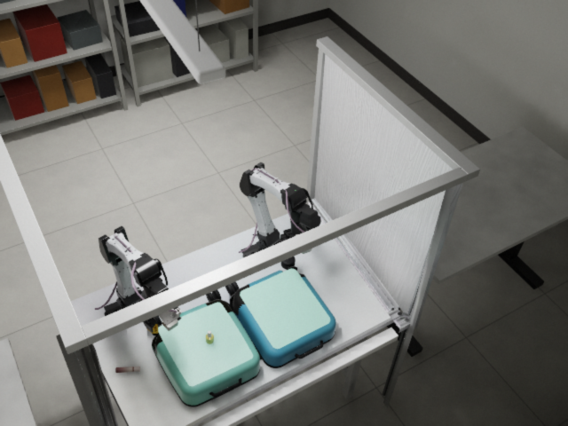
Operator: Quick check: how far is the spot at column 88, row 277 from the blue suitcase at pixel column 275, row 332 (m)?
Robot: 1.62m
Operator: How far is the spot at column 314, row 258 from me, looking through this camera (m)?
Robot: 2.69m
Operator: quick check: the spot at column 88, row 277 or the blue suitcase at pixel column 275, row 332 closer to cam?
Robot: The blue suitcase at pixel column 275, row 332
Operator: Checking: how far is the spot at column 106, row 352 from my camera right now (m)?
Robot: 2.34m
Operator: Measure how far the spot at column 495, row 254 and the spot at column 106, row 352 are from each other. Report lengths in m.
Robot: 1.71m
